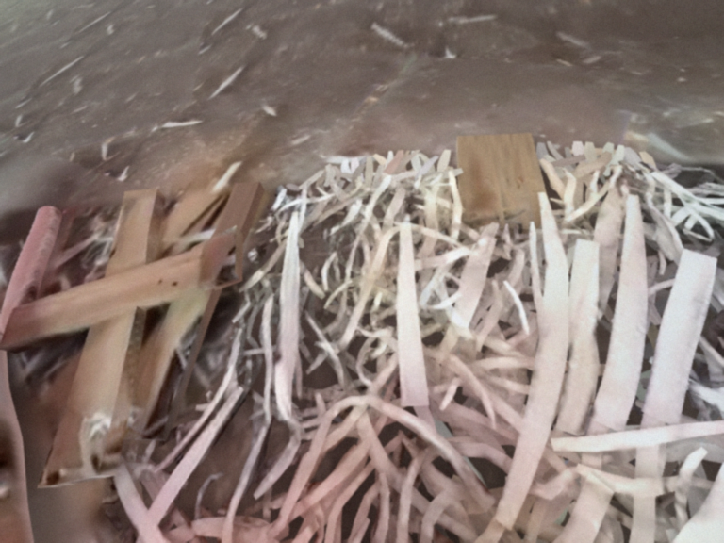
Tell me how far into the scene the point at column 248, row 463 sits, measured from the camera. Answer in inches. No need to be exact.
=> Its depth is about 7 in.
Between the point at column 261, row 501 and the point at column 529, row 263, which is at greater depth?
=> The more distant is the point at column 529, row 263.
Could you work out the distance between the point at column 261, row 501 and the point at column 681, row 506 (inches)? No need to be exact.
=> Around 8 in, point to point.
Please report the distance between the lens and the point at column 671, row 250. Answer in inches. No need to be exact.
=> 8 in from the camera.
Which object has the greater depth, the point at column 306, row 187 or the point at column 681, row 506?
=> Looks like the point at column 306, row 187.
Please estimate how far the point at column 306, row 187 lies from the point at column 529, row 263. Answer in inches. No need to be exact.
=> Straight line: 8 in.
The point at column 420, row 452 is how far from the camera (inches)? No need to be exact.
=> It's roughly 6 in from the lens.
